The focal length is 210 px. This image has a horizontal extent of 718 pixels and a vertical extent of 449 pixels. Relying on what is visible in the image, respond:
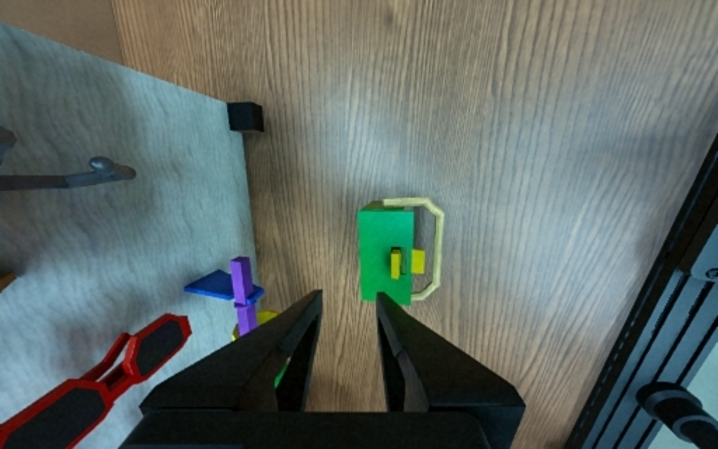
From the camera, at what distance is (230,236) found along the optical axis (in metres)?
0.311

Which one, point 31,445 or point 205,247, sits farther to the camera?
point 205,247

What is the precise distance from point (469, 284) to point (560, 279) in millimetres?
102

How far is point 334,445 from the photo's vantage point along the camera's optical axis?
0.122 feet

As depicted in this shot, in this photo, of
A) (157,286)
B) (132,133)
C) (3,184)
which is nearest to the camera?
(3,184)

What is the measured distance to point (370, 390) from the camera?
37.8cm

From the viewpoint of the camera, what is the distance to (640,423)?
25.7 cm

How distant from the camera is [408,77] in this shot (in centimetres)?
24.5

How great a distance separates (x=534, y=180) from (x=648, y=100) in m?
0.110

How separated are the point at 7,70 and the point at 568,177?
46.9 cm

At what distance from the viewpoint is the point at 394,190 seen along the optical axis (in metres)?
0.280

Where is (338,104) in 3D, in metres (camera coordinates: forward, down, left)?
(0.271, -0.156, 0.026)

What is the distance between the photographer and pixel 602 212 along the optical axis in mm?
231

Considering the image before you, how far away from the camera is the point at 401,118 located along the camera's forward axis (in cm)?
25.7

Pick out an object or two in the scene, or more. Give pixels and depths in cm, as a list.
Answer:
- sunglasses (65,430): 12.6 cm
- bar (241,277): 22.6 cm
- green box (396,230): 21.7 cm

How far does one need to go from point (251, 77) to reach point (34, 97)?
203 mm

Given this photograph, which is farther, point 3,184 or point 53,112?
point 53,112

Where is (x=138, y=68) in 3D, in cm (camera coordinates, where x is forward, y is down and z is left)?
(33.2, -24.9, 35.2)
